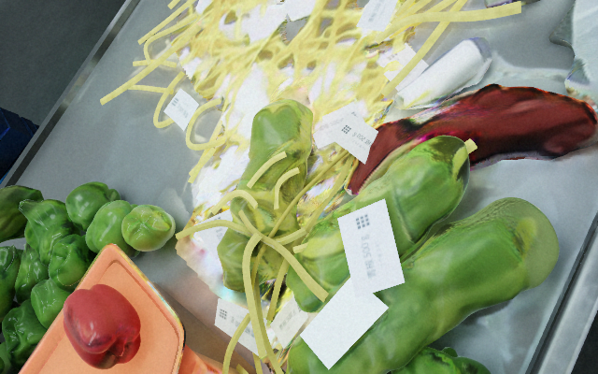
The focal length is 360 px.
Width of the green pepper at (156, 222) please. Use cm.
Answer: Something like 6.7 cm.
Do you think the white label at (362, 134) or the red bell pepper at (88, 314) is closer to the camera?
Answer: The closer one is the red bell pepper.
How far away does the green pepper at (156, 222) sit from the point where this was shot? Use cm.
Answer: I'd estimate 51.0 cm.
